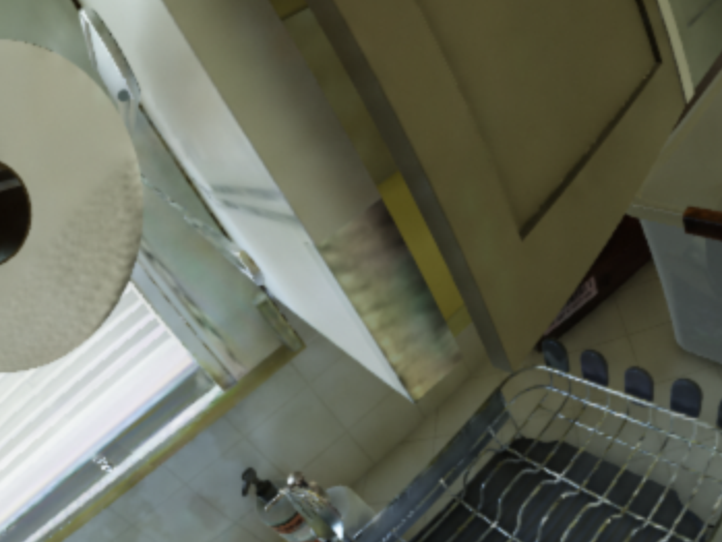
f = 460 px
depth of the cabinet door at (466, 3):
22.6 cm.
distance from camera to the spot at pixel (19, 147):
13.5 cm.
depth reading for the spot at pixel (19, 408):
43.1 cm.
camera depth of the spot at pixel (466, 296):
25.9 cm.
